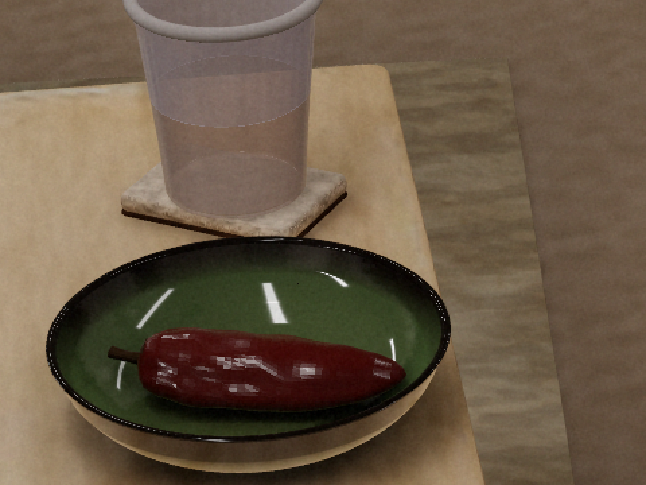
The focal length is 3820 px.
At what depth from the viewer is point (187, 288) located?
1.956 m

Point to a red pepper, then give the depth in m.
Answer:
[209,363], 1.872 m

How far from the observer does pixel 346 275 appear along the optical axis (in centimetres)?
194.9

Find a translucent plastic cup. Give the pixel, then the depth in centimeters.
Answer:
(225,159), 202.7 centimeters

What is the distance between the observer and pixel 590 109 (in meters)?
3.131

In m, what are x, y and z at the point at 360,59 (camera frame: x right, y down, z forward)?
(0.031, -0.154, 3.232)

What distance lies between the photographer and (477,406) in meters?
2.725

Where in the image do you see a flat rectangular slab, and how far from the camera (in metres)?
(159, 204), 2.068 metres

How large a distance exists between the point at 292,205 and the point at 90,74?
1191 millimetres

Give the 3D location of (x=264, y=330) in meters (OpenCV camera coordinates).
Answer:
(-0.030, 0.045, 1.947)

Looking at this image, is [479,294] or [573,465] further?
[479,294]

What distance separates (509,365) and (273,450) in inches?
38.82

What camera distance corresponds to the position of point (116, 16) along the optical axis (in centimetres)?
332.8

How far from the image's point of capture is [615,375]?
9.055 ft

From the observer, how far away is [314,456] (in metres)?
1.814

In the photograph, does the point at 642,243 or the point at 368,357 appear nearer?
the point at 368,357

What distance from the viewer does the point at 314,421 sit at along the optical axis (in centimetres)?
187.5

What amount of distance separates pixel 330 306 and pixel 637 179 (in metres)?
1.104

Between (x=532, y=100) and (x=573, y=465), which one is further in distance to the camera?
(x=532, y=100)
